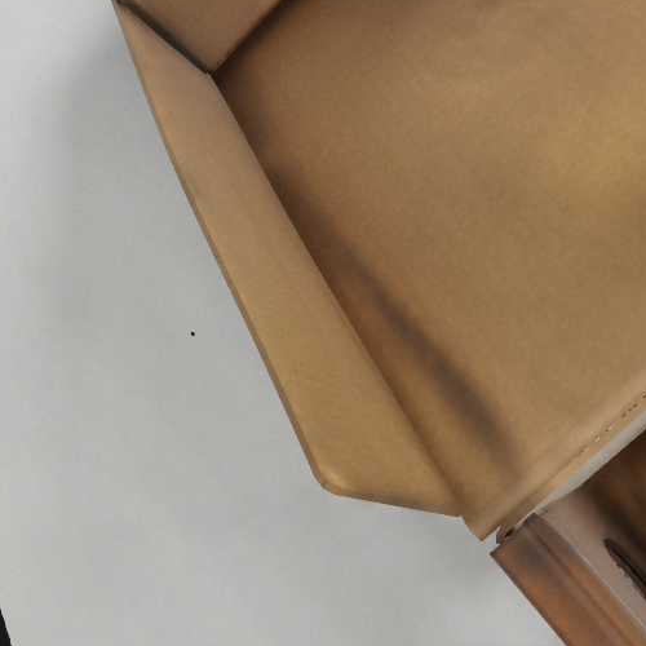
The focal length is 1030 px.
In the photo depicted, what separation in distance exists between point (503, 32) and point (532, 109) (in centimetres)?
3.0

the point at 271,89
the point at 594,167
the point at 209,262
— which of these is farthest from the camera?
the point at 209,262

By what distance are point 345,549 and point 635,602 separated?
111 millimetres

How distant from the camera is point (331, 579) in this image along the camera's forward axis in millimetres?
325

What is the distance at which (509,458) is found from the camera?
0.611 ft

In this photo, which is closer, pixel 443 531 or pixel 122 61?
pixel 443 531

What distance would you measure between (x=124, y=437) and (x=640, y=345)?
0.214 meters

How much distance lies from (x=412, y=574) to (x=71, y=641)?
0.125m

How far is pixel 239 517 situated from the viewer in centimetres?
33.6

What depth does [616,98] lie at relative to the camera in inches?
8.37

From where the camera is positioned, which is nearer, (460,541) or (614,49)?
(614,49)

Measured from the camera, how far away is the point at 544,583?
0.588 ft

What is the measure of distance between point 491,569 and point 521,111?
5.75 inches

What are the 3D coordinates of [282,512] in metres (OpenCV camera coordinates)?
(-0.013, 0.061, 0.332)

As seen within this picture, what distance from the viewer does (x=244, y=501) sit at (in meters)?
0.336

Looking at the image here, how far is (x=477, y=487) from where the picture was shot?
0.188m

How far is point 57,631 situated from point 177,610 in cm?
4.7

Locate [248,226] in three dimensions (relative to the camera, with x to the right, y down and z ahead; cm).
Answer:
(-1.7, -2.2, 24.2)

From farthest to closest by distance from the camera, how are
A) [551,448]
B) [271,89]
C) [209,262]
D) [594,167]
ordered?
[209,262], [271,89], [594,167], [551,448]

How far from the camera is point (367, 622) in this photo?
0.321 m

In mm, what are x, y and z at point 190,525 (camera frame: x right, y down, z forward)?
(-44, 68, 342)

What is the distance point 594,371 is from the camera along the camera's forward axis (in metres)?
0.184

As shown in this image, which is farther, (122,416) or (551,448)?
(122,416)
